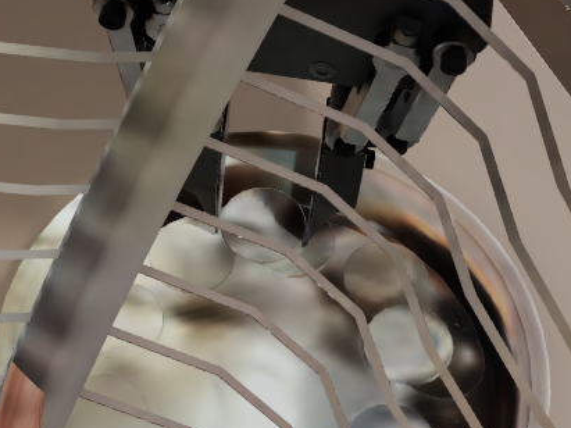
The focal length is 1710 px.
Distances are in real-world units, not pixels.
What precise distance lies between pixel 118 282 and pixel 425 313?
0.271 metres

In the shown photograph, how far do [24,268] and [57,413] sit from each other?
0.242 metres

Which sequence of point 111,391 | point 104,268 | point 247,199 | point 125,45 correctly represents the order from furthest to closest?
point 247,199 → point 111,391 → point 125,45 → point 104,268

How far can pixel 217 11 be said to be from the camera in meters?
0.187

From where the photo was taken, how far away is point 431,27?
0.386 meters

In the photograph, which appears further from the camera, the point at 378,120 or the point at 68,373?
the point at 378,120

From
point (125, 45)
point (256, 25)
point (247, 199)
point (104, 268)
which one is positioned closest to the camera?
point (256, 25)

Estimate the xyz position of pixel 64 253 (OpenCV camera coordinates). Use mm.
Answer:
(-28, 5, 214)

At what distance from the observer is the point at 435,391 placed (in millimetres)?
469

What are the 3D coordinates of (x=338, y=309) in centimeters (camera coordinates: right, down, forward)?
(1.5, 2.7, 48.1)

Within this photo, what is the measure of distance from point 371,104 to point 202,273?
101 mm

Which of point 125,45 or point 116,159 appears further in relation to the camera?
point 125,45

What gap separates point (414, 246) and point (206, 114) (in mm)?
303

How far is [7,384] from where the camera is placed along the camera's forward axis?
0.162 meters

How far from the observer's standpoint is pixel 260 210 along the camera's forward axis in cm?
49.3

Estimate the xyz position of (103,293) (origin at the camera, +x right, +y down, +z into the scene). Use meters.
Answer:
(-0.023, 0.010, 0.216)

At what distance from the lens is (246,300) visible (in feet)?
1.577

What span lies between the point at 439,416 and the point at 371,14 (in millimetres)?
130

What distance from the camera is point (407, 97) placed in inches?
16.26

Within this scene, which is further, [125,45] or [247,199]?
[247,199]

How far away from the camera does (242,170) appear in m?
0.497

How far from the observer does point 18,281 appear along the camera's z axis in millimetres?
463

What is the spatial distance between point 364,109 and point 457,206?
0.090 m
